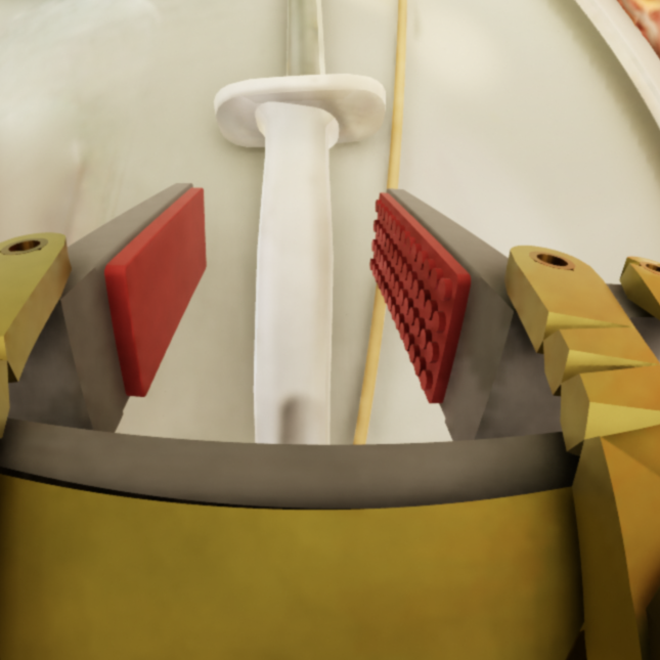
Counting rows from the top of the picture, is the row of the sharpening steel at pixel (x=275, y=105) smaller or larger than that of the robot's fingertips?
smaller
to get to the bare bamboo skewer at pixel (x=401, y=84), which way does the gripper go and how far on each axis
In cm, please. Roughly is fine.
right 5cm, up 4cm, forward 8cm
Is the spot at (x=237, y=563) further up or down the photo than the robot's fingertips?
down
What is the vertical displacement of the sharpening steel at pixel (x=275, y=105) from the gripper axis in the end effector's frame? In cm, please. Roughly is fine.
up 3cm
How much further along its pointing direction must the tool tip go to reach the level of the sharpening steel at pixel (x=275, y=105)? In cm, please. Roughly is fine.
3cm
